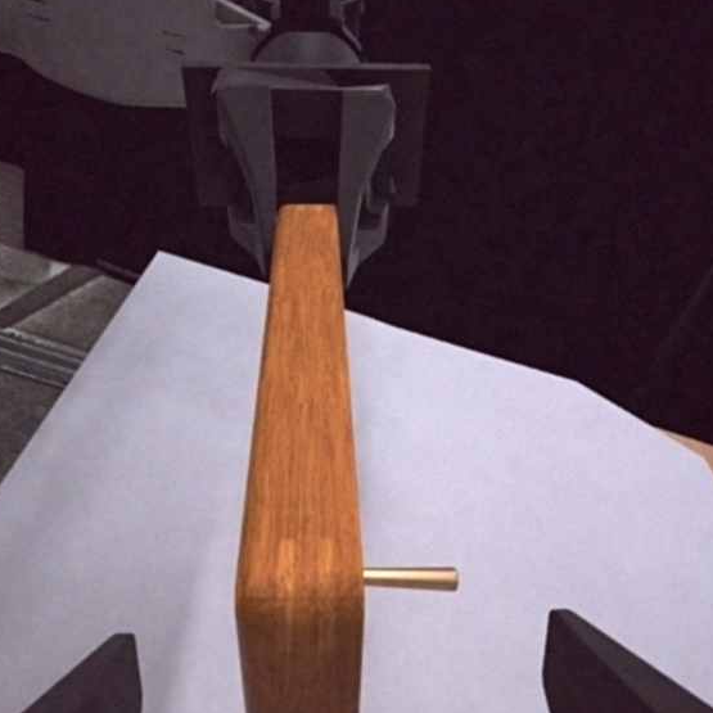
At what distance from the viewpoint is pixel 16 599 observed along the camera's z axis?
0.999ft

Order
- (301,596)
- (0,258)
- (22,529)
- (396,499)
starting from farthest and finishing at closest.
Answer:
1. (0,258)
2. (396,499)
3. (22,529)
4. (301,596)

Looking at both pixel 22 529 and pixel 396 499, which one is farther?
pixel 396 499

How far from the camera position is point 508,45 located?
142.2cm

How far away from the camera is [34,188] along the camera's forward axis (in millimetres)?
1743

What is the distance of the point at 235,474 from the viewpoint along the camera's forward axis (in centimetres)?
41.0

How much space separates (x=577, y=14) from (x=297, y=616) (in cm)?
153.8

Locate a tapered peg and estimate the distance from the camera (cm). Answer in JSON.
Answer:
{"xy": [450, 574], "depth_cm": 23.5}

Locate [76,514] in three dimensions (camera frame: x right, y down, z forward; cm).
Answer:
(-14.0, 7.9, 35.0)

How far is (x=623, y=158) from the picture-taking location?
1.548m

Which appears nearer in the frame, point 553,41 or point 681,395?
point 553,41

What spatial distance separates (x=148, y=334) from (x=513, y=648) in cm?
31.0

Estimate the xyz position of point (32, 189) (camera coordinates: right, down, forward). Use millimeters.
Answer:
(-819, -423, 1745)

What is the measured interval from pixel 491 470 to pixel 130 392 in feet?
0.826

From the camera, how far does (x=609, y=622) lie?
41.4 cm

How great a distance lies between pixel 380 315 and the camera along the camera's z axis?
1.764m

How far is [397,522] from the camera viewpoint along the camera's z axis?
0.423m

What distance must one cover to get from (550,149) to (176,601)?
4.661 ft
